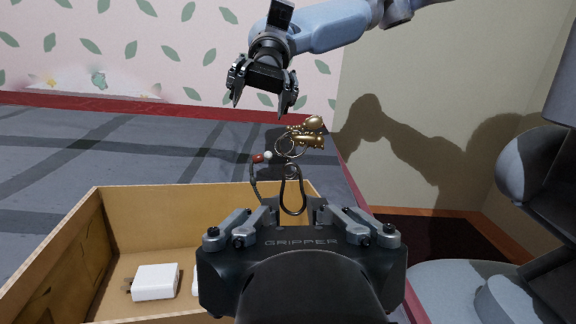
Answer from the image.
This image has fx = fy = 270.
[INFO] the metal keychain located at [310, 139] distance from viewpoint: 22 centimeters.
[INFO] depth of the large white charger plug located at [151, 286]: 33 centimeters.
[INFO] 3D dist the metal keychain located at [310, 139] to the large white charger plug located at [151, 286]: 27 centimeters.
